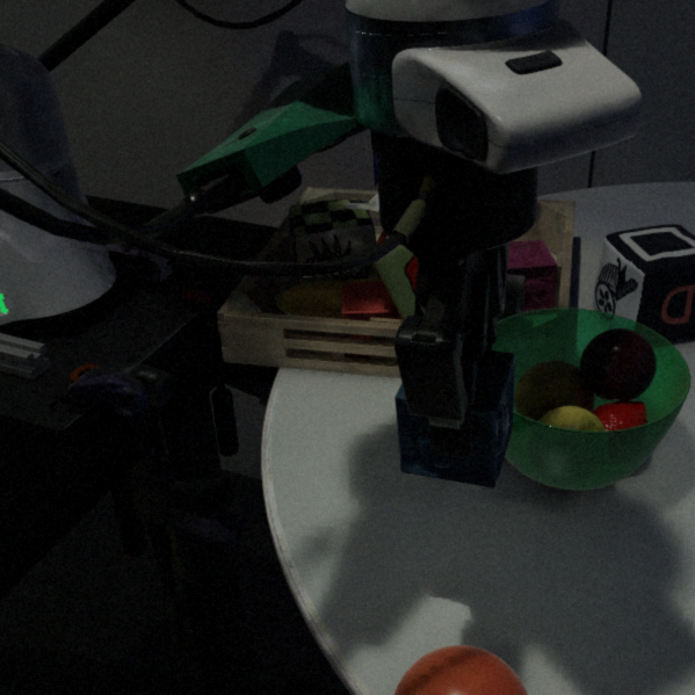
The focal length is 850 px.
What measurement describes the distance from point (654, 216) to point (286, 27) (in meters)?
0.837

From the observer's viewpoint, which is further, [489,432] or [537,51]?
[489,432]

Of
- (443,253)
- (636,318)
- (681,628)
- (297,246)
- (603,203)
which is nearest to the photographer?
(443,253)

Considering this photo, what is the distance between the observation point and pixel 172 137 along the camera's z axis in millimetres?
1764

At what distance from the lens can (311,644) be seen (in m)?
1.785

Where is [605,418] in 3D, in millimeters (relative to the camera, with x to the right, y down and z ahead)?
(185, 51, 603)

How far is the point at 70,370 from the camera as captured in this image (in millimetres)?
820

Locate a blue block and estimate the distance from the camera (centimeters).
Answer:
[499, 396], 43.8 centimeters

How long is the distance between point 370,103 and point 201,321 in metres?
0.590

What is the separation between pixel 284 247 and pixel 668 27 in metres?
0.774

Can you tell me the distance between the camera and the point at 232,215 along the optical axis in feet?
5.917

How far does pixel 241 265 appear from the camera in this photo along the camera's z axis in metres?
0.295

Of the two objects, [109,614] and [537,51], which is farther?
[109,614]

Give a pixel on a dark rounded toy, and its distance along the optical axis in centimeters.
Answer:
[613,375], 59.9 centimeters

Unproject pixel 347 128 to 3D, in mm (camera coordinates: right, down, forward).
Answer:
(0, -97, 374)

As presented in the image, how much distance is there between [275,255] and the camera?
844 mm

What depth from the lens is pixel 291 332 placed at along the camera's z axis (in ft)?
2.633

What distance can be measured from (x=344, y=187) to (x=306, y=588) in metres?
1.198

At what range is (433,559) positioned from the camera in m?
0.560
